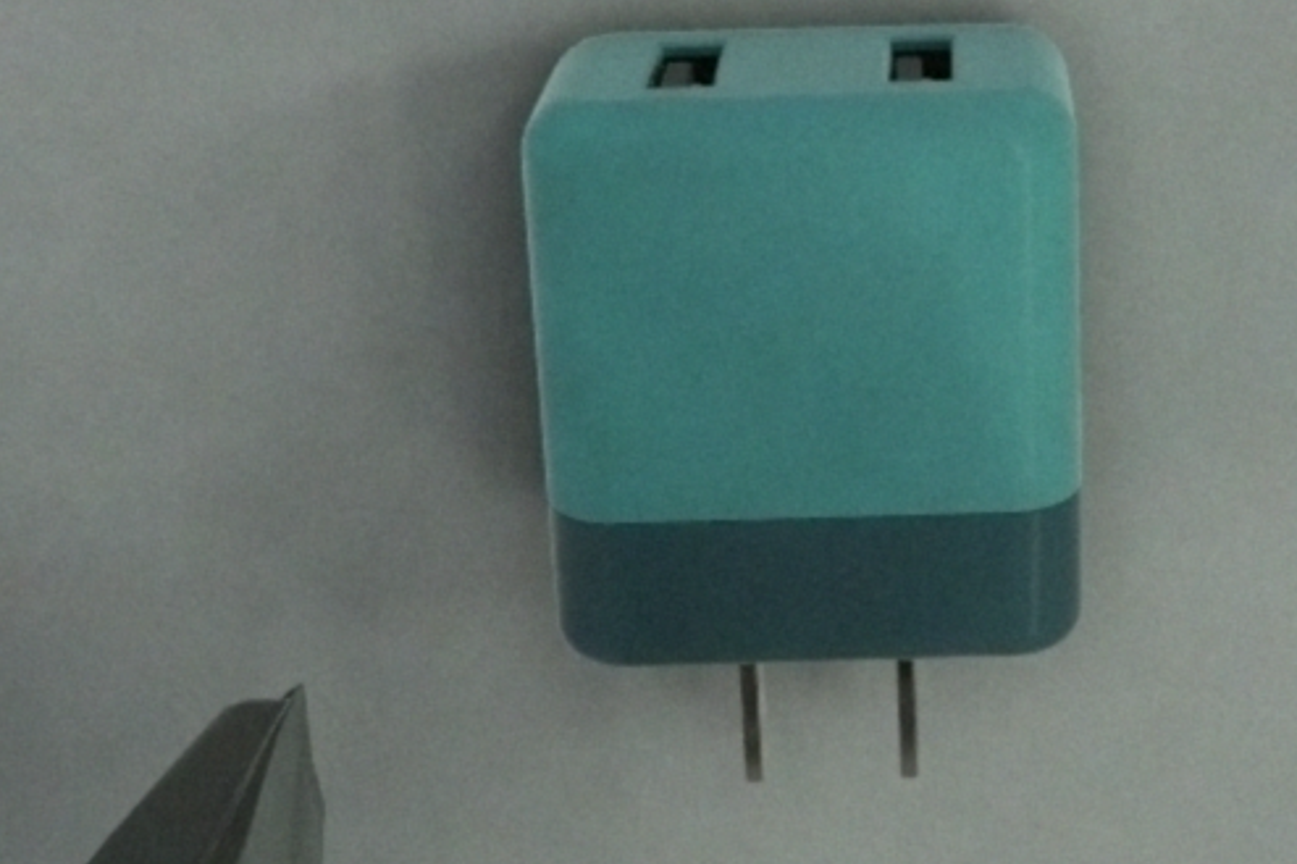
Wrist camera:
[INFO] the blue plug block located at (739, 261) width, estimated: 4.0cm
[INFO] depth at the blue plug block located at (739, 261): 19.7cm
